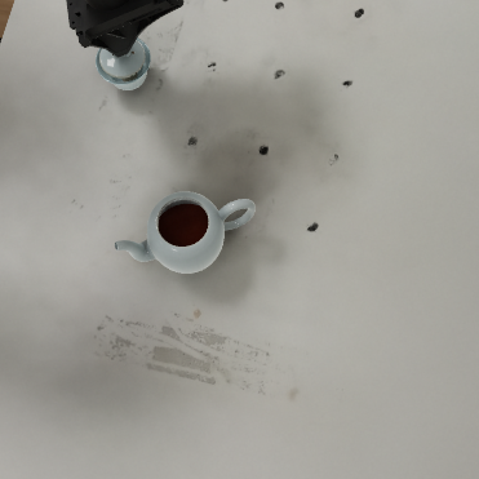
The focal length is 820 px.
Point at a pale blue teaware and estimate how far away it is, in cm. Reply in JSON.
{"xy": [133, 63], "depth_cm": 82.2}
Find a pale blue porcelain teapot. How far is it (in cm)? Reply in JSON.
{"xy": [172, 224], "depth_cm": 77.2}
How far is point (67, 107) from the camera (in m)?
0.87
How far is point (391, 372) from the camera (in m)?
0.74
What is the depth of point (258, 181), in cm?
82.0
